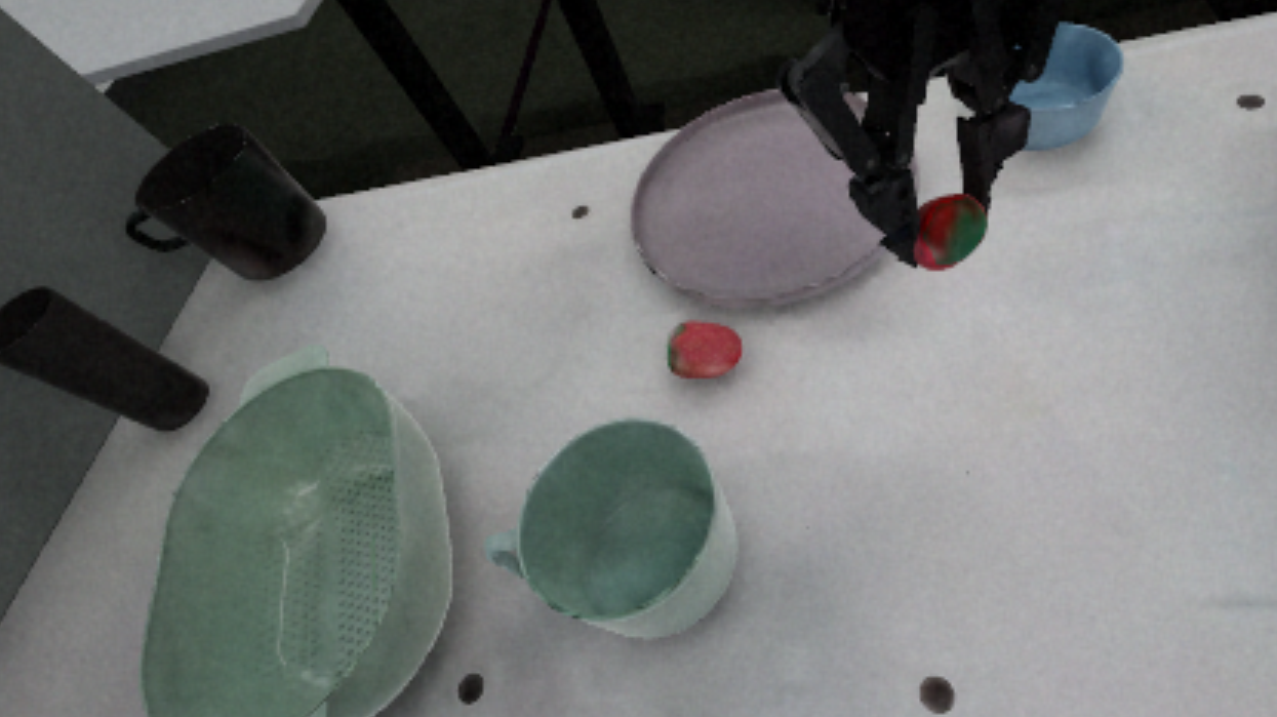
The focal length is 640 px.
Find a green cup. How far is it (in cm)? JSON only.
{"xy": [650, 564], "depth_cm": 43.8}
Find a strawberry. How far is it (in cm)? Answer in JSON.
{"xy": [943, 235], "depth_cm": 33.8}
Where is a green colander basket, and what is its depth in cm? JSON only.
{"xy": [343, 576], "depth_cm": 49.4}
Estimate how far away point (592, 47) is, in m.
1.51
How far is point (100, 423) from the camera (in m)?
0.65
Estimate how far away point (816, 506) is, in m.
0.43
